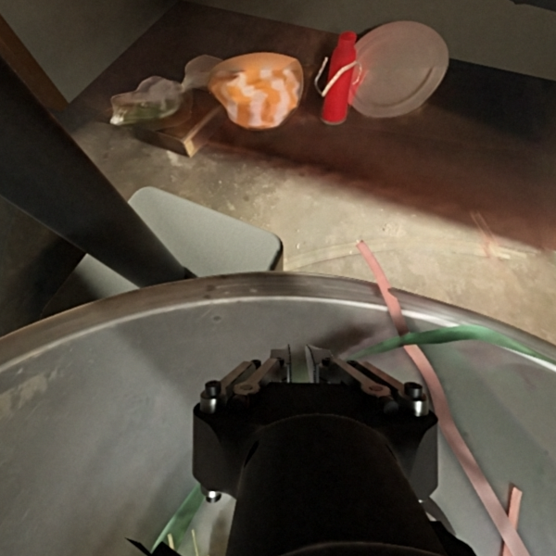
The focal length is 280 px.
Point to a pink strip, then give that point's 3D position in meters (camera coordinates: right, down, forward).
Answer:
(440, 406), at (0.129, 0.099, 0.243)

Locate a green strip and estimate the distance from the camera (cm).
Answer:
[461,332], 25.0 cm

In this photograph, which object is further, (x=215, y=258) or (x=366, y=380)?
(x=215, y=258)

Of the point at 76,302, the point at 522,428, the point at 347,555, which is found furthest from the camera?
the point at 76,302

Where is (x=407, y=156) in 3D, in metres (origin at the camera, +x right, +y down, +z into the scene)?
(0.618, -0.618, 1.341)

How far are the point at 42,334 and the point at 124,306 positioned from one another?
79mm

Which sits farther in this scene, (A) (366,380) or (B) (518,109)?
(B) (518,109)

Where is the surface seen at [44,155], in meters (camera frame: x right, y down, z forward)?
(-0.306, -0.164, 0.340)

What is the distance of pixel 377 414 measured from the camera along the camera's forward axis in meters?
0.112

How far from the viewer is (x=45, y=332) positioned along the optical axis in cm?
26.9

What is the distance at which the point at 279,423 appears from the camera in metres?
0.088

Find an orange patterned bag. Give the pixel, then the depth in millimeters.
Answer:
(254, 107), 1294 millimeters

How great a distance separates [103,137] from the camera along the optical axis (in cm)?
140.5

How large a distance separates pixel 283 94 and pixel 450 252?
105.5cm

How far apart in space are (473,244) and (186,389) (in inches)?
51.35

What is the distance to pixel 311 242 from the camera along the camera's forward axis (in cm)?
119.3

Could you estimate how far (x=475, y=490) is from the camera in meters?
0.235

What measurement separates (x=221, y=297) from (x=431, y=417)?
0.687 feet

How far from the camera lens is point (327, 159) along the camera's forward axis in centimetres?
133.9

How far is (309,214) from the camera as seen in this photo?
1.238 meters
